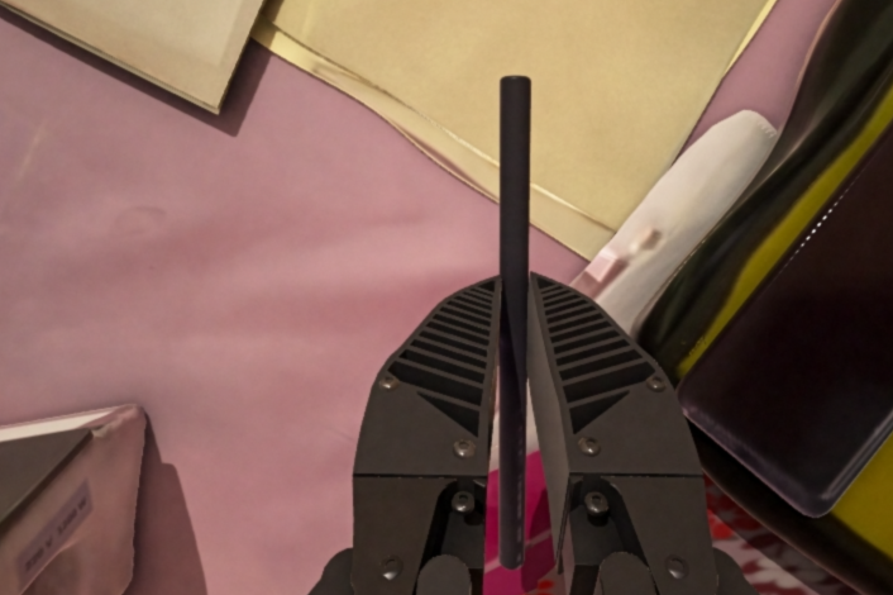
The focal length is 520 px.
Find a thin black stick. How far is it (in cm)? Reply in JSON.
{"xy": [517, 180], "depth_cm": 13.3}
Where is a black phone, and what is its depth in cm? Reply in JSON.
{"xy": [777, 380], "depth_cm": 21.9}
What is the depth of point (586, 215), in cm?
29.4
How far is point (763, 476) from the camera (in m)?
0.220
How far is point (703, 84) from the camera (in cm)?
28.4
